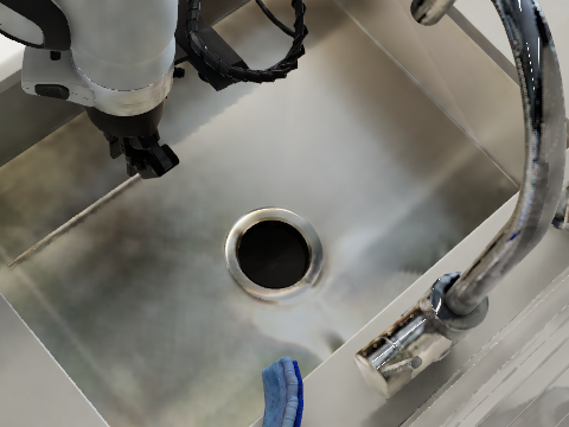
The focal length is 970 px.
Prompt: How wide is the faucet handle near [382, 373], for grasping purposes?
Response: 4.7 centimetres.

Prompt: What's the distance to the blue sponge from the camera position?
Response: 80.9 centimetres.

